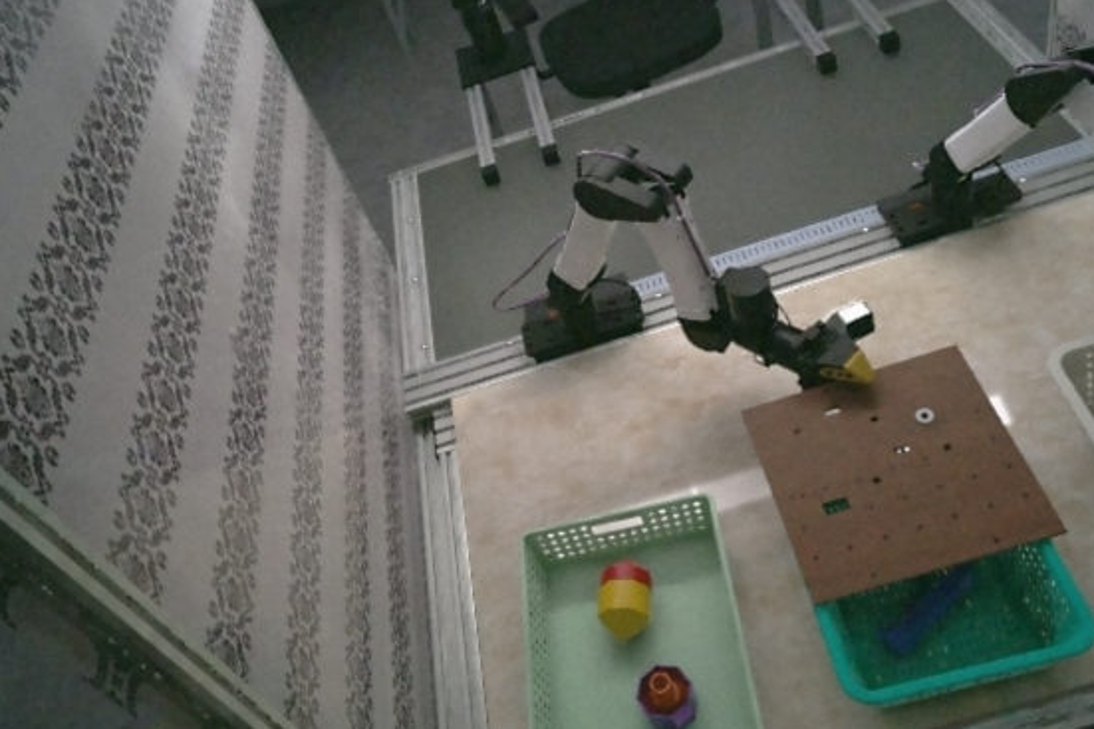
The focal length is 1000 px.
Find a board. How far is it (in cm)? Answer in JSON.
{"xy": [880, 541], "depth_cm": 112.0}
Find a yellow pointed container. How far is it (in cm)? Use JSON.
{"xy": [620, 616], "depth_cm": 120.9}
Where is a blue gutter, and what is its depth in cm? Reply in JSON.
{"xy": [957, 583], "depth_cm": 114.7}
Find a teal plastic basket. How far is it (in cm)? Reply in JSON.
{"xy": [846, 636], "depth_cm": 116.1}
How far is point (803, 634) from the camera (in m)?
1.19
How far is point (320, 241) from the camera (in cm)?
145.5
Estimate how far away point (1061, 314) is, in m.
1.41
